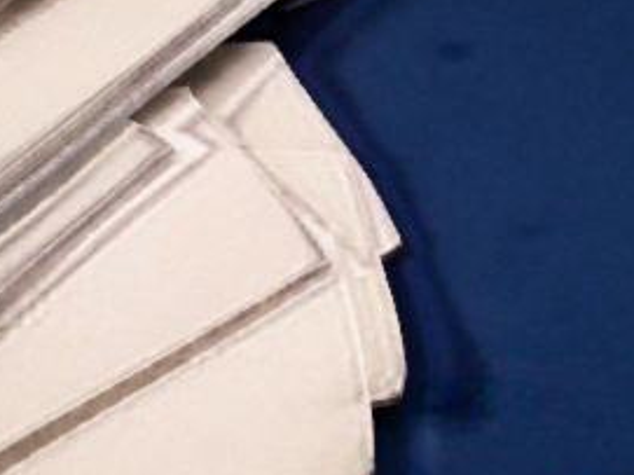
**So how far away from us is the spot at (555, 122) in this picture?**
0.617m

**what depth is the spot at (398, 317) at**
0.596m

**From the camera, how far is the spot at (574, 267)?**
0.596m

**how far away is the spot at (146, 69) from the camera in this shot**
0.621m

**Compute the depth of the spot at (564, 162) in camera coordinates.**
0.611m

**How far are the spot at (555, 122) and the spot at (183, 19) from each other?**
0.051m

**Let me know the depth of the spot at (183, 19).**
0.627m

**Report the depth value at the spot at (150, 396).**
0.584m

